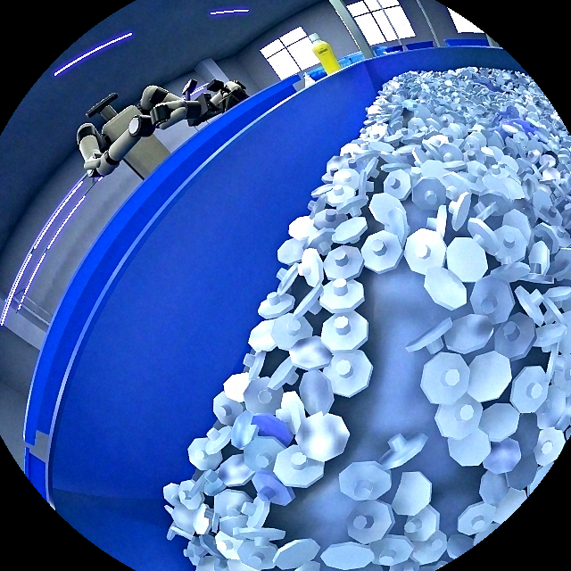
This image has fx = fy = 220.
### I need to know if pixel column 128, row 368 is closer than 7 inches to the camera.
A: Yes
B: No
A

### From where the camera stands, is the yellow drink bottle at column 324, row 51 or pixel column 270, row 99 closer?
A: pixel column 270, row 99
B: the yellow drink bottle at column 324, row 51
A

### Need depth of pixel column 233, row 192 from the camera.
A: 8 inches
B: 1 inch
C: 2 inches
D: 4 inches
D

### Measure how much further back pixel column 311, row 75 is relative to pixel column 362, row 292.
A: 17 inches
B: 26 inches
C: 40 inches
B

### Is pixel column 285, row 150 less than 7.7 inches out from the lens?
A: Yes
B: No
A

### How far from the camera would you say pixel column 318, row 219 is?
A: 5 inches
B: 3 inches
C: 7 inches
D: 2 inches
B

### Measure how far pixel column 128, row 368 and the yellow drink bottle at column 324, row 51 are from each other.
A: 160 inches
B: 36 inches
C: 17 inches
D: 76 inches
B

